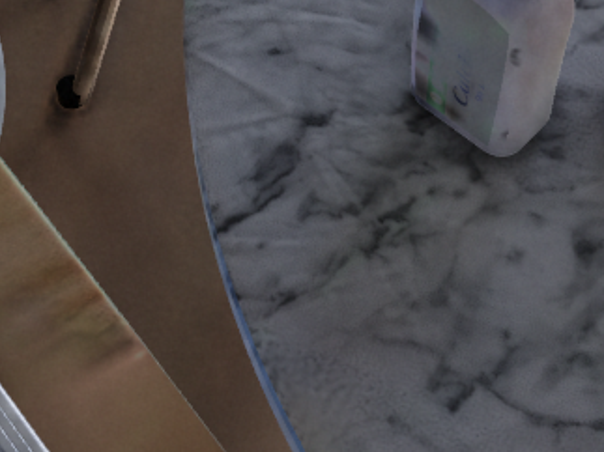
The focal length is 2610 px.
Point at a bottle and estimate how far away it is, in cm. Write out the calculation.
Pixel: (472, 36)
Opposite edges: (413, 21), (562, 57)
Size in the image = sqrt((562 - 413)^2 + (57 - 21)^2) = 153 px
Physical size: about 6.4 cm
Depth = focal length * physical size / size in the image = 2610 * 6.4 / 153 = 109.2 cm
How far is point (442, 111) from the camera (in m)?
1.119
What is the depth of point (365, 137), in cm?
112.4
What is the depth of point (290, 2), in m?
1.157
